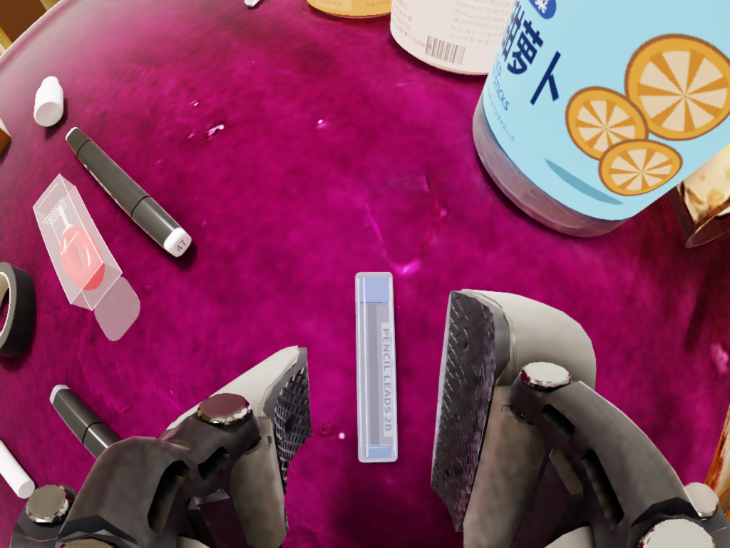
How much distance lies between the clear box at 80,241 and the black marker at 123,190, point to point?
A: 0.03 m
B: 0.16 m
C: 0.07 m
A
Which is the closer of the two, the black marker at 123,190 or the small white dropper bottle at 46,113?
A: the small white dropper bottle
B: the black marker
B
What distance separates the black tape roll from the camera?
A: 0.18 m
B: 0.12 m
B
